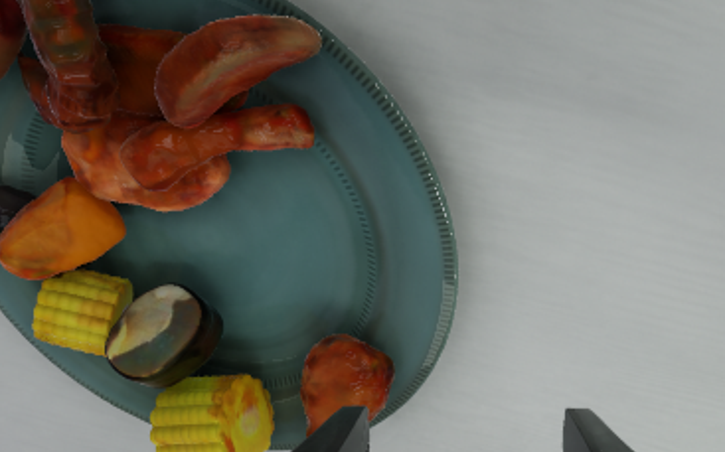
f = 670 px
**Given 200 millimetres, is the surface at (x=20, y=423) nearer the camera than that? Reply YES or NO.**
NO

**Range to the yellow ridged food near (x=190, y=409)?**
303 millimetres

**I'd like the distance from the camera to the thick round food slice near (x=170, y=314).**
305 millimetres

